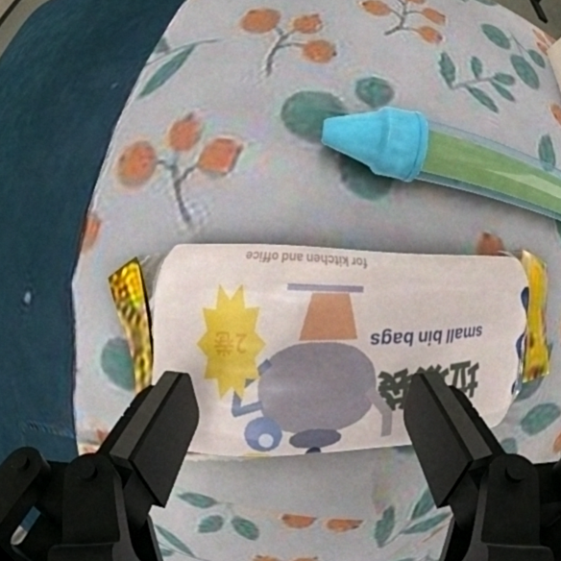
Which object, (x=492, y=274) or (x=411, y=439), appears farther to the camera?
(x=492, y=274)

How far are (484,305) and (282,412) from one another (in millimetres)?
91

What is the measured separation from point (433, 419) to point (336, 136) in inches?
4.21

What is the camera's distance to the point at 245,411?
0.10m

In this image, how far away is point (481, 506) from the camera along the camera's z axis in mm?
30

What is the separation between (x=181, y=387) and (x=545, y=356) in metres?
0.18

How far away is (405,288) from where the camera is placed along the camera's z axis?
3.82 inches

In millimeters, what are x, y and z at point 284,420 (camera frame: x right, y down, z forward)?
(1, 54, 100)

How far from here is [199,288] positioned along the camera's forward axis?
0.331ft

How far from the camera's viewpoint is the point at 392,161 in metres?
0.10

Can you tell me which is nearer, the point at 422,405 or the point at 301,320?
the point at 422,405

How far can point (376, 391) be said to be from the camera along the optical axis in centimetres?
9.8

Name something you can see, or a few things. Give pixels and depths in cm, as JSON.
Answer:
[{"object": "toy tube", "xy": [397, 157], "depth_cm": 9.8}]

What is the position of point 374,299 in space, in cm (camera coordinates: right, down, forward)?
(3.3, 0.7, 9.7)

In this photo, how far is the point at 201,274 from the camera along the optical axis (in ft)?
0.34

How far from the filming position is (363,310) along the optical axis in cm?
9.7

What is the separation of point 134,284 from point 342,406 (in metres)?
0.11
